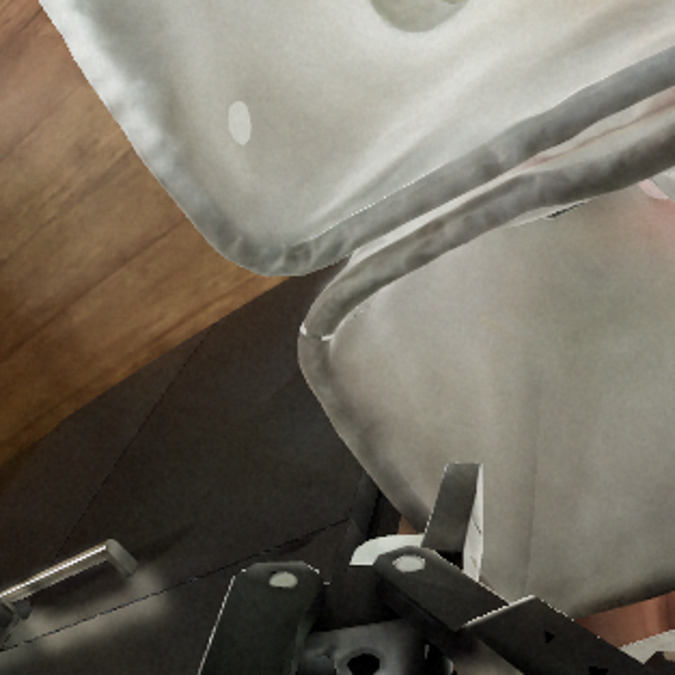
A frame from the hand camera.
real distance the surface at (436, 639) to the surface at (648, 352) (cm) ... 53.7
the surface at (436, 639) depth value (cm) ... 9.6
the surface at (501, 376) z distance from camera (cm) ... 58.4
the surface at (648, 352)-the surface at (22, 557) closer to camera ... surface at (648, 352)
farther from camera (the surface at (324, 309) vs the surface at (145, 430)) ... surface at (145, 430)
3D distance between the surface at (145, 430) and the surface at (393, 272) (cm) ... 58.4
